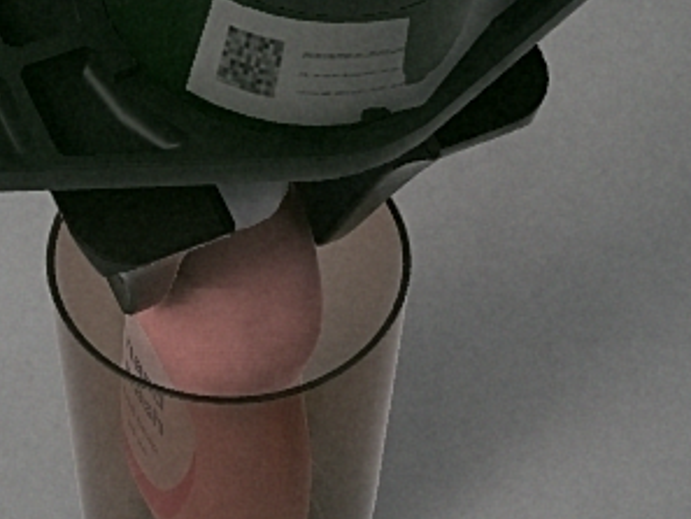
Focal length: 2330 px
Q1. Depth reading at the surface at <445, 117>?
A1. That's 356 mm.

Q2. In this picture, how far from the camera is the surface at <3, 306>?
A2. Roughly 559 mm from the viewpoint.

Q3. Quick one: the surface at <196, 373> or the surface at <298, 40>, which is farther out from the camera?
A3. The surface at <196, 373>, by depth.

